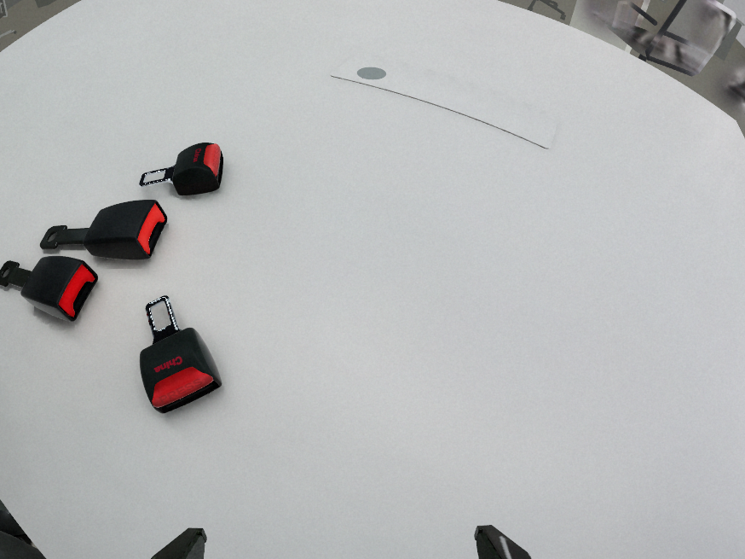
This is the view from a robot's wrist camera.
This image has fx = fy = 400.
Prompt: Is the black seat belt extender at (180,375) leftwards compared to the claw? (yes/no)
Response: yes

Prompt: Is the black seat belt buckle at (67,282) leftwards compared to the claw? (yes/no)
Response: yes

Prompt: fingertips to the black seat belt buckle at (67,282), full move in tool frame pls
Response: 0.231 m left / 0.020 m up / 0.202 m forward

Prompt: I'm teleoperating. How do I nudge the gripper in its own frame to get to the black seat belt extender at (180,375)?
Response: 0.106 m left / 0.029 m down / 0.142 m forward

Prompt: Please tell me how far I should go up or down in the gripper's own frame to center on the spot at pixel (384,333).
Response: 0.022 m down

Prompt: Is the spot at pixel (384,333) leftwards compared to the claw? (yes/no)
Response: no

